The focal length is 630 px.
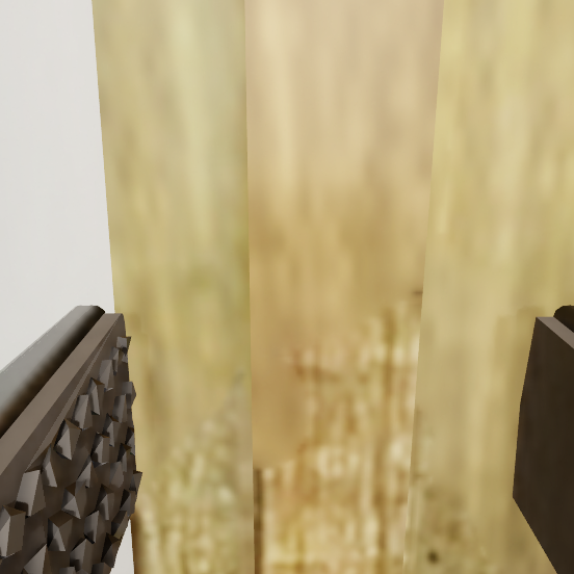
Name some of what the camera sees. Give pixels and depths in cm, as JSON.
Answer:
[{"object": "thin tan wooden strip", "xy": [327, 345], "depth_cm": 8.2}]

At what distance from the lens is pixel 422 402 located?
0.290 ft

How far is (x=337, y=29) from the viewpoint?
0.234 ft

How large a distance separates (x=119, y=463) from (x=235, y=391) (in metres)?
0.024

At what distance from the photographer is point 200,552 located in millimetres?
95

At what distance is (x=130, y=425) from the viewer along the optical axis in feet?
0.245

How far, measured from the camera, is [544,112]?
77mm

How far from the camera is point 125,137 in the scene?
77mm

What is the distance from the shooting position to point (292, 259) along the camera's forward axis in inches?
3.10

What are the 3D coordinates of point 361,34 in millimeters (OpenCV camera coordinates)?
(8, -28, 71)

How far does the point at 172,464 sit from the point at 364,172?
5.0 centimetres

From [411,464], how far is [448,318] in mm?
23

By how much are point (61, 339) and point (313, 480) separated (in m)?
0.043

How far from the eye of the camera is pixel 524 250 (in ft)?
0.269

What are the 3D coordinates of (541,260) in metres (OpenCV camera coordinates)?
(0.033, -0.003, 0.082)
